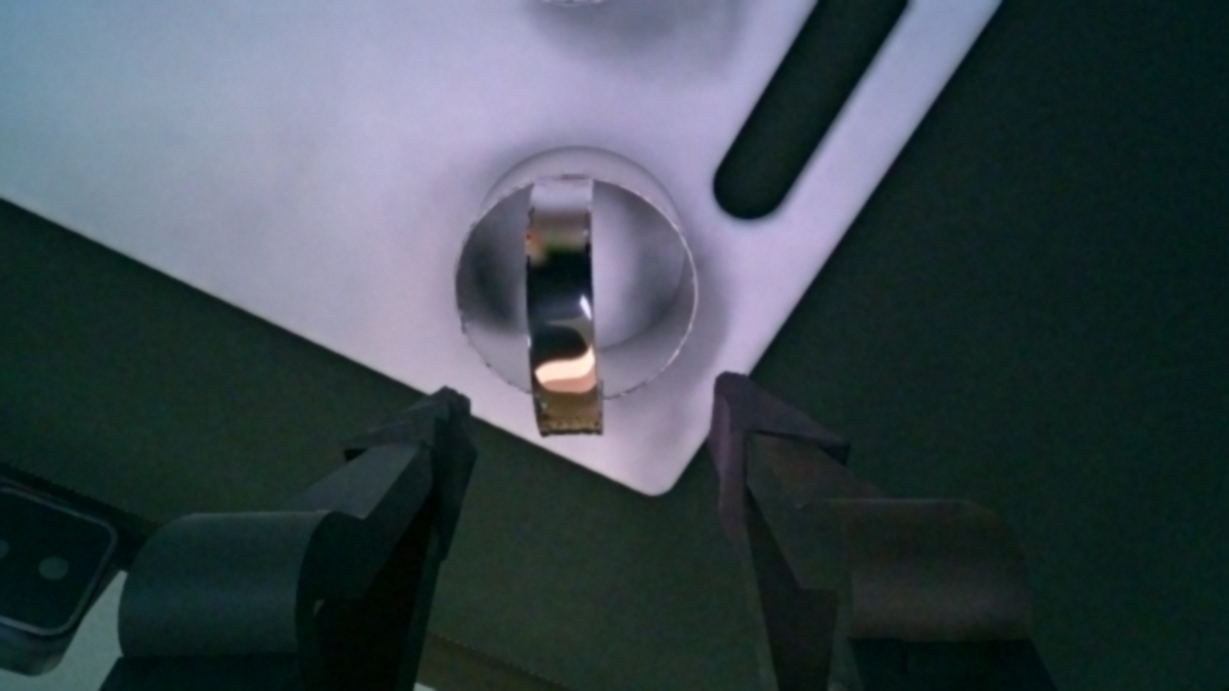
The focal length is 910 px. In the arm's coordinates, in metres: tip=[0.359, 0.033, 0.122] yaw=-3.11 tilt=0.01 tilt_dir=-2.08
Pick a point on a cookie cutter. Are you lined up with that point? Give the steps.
Cookie cutter: pixel (557, 351)
Going straight down, the gripper lands at: (595, 353)
Offset right in the picture: about -0.008 m
Offset up in the picture: about 0.000 m
Picture right, in the arm's axes = (cos(yaw), sin(yaw)) = (cos(-3.11), sin(-3.11)) = (-1.000, -0.032)
Picture up, in the arm's axes = (-sin(yaw), cos(yaw)) = (0.032, -1.000)
Move = offset right * picture right + offset up * picture up = -0.008 * (-1.000, -0.032) + 0.000 * (0.032, -1.000) = (0.008, 0.000) m
New position = tip + move = (0.359, 0.033) + (0.008, 0.000) = (0.367, 0.033) m
Length of the move = sqrt(0.008^2 + 0.000^2) = 0.008 m
Lined up (within 0.02 m)? 0.008 < 0.02, so yes
